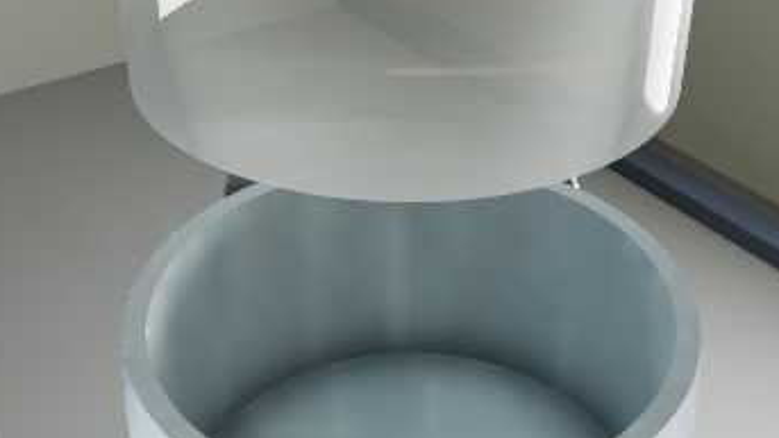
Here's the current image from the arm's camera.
[INFO] wrist-cam end effector alignment to the point at [334, 305]: 0.006 m left, 0.001 m up
[INFO] the point at [389, 287] side-to-side offset from the jaws: 0.001 m left
[INFO] wrist-cam end effector alignment to the point at [400, 275]: 0.000 m left, 0.003 m up
[INFO] the point at [389, 287] vertical misalignment, end effector frame: 0.002 m up
